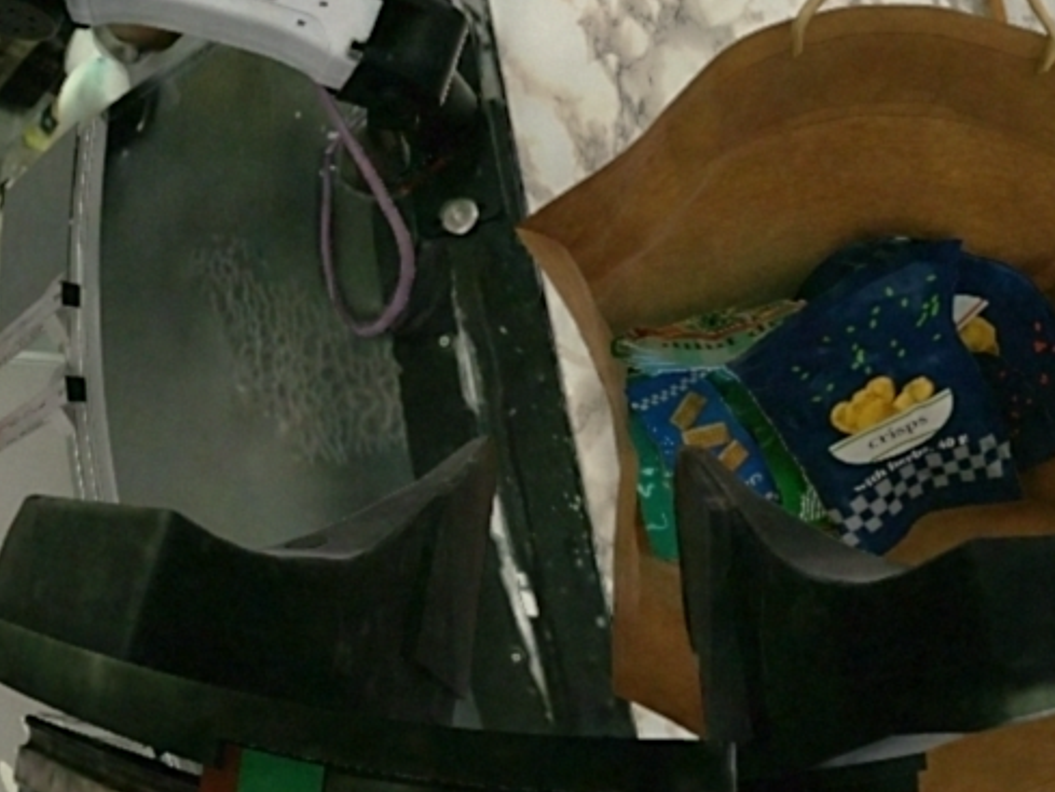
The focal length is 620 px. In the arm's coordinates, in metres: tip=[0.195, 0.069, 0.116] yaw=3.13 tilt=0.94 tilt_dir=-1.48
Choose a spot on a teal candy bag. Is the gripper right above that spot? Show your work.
Teal candy bag: pixel (723, 335)
Spot straight below the gripper: (620, 429)
Error right in the picture ~ 0.036 m
Error up in the picture ~ 0.044 m
Picture right, in the arm's axes = (cos(yaw), sin(yaw)) = (cos(3.13), sin(3.13)) = (-1.000, 0.012)
Picture up, in the arm's axes = (-sin(yaw), cos(yaw)) = (-0.012, -1.000)
Move = error right * picture right + error up * picture up = 0.036 * (-1.000, 0.012) + 0.044 * (-0.012, -1.000) = (-0.037, -0.044) m
Target = tip + move = (0.195, 0.069) + (-0.037, -0.044) = (0.158, 0.025) m
Length of the move = sqrt((-0.037)**2 + (-0.044)**2) = 0.057 m
Lined up (within 0.02 m)? 0.057 >= 0.02, so no
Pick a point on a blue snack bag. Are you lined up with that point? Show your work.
Blue snack bag: pixel (851, 404)
Spot straight below the gripper: (620, 429)
Error right in the picture ~ 0.103 m
Error up in the picture ~ 0.013 m
Picture right, in the arm's axes = (cos(yaw), sin(yaw)) = (cos(3.13), sin(3.13)) = (-1.000, 0.012)
Picture up, in the arm's axes = (-sin(yaw), cos(yaw)) = (-0.012, -1.000)
Move = error right * picture right + error up * picture up = 0.103 * (-1.000, 0.012) + 0.013 * (-0.012, -1.000) = (-0.103, -0.012) m
Target = tip + move = (0.195, 0.069) + (-0.103, -0.012) = (0.092, 0.057) m
Length of the move = sqrt((-0.103)**2 + (-0.012)**2) = 0.104 m
Lined up (within 0.02 m)? 0.104 >= 0.02, so no
